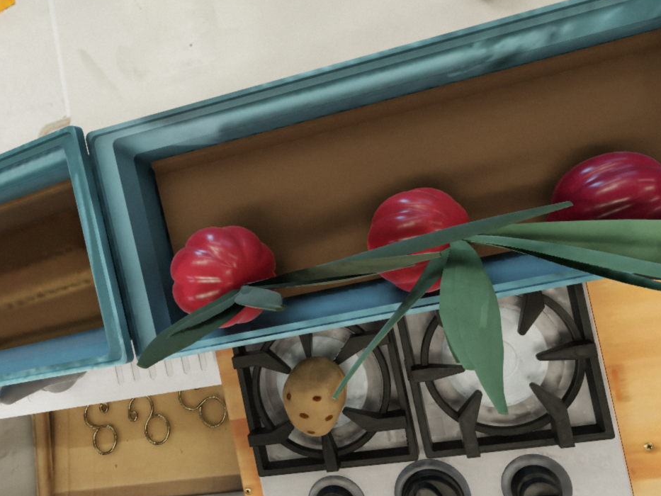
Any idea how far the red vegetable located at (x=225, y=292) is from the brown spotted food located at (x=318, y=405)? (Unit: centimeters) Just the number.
16.9
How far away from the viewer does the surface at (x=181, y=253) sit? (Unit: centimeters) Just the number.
14.0
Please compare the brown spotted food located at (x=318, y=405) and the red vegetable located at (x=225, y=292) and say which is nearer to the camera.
red vegetable
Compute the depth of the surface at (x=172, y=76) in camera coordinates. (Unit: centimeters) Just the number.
100.4
